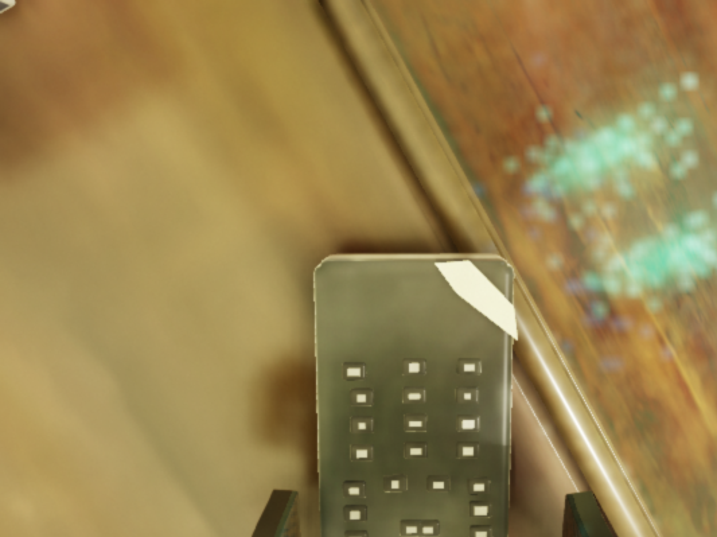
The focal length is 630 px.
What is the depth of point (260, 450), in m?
0.195
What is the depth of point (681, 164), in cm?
28.2
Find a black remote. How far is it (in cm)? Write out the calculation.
Pixel: (388, 452)
Opposite edges: (317, 396), (510, 396)
Span in the image = 510 - 317 = 193 px
Real span ≈ 5.0 cm
Distance from the camera = focal length × real span / span in the image = 630 × 5.0 / 193 = 16.3 cm
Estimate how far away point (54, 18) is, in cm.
17.5
